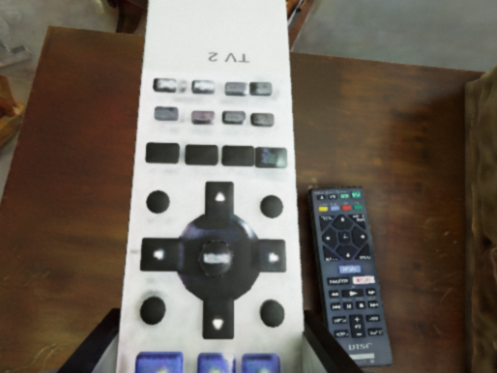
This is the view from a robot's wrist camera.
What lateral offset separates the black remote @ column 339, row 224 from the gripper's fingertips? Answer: right by 9.9 centimetres
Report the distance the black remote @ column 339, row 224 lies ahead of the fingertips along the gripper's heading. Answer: approx. 13.1 centimetres
